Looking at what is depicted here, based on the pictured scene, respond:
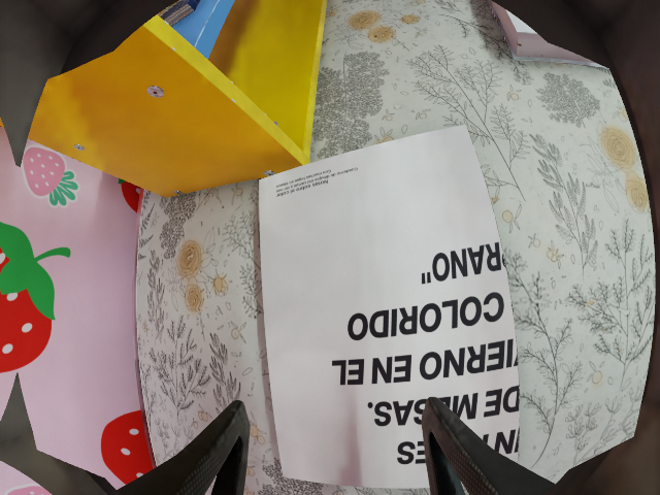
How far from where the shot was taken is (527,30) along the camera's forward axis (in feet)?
0.510

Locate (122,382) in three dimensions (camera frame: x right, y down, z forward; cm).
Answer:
(-27.3, 17.7, 29.4)

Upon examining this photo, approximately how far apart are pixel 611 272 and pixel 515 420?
123mm

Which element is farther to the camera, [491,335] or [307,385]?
[307,385]

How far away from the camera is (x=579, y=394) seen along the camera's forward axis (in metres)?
0.132

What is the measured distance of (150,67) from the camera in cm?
11.5

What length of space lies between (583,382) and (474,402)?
93 millimetres

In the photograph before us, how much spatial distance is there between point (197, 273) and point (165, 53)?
21.1 centimetres

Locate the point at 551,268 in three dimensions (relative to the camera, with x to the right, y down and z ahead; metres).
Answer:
(0.148, 0.014, 0.159)

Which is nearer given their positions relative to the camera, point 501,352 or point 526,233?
point 501,352

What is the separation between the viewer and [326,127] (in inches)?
9.76

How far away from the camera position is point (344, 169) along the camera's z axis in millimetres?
189

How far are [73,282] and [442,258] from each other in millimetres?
394

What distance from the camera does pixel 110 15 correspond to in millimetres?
10

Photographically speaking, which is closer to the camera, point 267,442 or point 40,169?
point 267,442

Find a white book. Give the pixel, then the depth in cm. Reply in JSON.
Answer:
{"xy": [427, 292], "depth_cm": 15.5}

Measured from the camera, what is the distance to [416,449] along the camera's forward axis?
0.137m

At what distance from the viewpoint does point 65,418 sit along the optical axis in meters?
0.202
